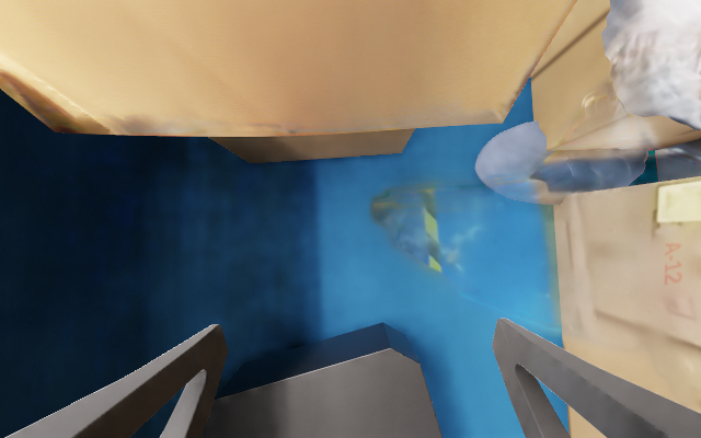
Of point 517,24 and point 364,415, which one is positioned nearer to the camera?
point 517,24

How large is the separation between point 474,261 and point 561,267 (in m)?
0.283

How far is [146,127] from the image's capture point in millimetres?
364

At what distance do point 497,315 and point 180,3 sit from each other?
111.3 centimetres

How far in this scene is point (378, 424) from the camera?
0.736 meters

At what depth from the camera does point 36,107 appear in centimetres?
33.6

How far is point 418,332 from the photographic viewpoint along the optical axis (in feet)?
3.250

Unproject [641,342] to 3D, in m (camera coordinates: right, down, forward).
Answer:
(0.714, 0.303, 0.708)

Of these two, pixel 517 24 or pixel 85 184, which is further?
pixel 85 184

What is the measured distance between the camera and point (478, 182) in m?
1.008

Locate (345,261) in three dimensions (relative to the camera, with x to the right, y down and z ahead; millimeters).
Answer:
(-17, 147, 1005)

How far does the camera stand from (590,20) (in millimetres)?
747

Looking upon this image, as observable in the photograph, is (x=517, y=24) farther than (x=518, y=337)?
Yes

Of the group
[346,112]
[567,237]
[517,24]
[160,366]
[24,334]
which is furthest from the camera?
[24,334]

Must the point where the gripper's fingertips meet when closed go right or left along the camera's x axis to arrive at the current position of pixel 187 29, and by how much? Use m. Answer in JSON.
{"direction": "left", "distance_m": 0.149}

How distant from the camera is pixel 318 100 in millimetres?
330

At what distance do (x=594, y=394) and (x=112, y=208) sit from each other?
132.4 centimetres

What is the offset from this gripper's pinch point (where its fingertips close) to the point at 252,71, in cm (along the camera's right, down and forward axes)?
(-10.4, -19.4, 19.1)

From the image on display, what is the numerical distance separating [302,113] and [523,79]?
25.2 cm

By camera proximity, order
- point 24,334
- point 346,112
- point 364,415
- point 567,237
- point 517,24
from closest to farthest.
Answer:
point 517,24
point 346,112
point 364,415
point 567,237
point 24,334

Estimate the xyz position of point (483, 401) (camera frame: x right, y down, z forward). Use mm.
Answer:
(451, 618, 977)

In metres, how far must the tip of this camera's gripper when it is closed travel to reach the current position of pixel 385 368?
0.727

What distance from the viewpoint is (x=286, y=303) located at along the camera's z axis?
100.3 centimetres

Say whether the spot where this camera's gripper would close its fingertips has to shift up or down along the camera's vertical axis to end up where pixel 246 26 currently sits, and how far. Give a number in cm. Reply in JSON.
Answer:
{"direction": "up", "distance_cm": 21.5}

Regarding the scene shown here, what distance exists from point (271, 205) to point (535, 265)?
0.939 meters

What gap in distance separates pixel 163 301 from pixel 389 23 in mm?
1122

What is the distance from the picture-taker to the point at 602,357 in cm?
82.1
